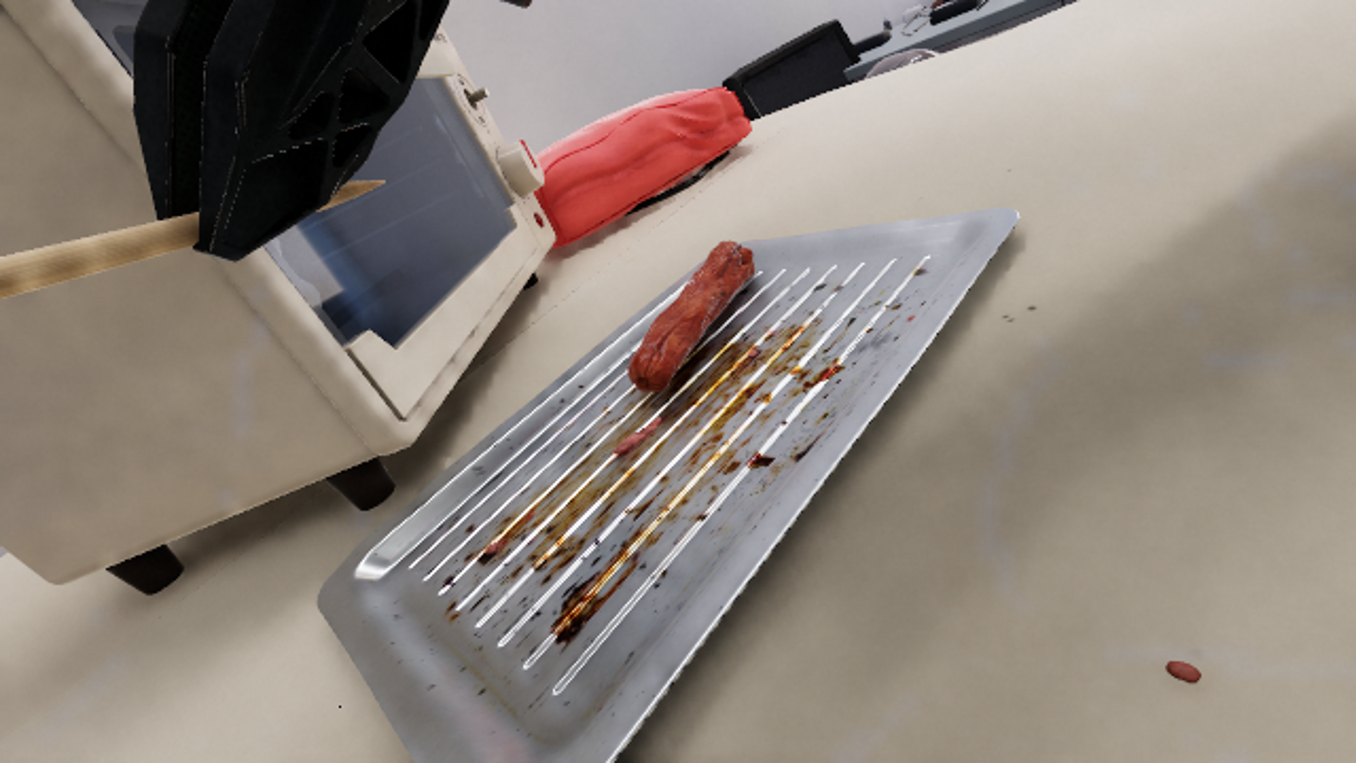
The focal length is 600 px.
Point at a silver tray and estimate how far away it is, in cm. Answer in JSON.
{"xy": [577, 619], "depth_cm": 13.2}
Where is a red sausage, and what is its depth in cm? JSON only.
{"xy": [712, 291], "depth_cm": 22.9}
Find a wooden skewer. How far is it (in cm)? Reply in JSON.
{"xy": [111, 251], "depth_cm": 9.0}
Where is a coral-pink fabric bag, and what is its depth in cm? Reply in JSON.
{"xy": [666, 143], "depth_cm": 50.5}
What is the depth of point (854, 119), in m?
0.47
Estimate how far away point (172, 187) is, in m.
0.10
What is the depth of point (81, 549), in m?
0.24
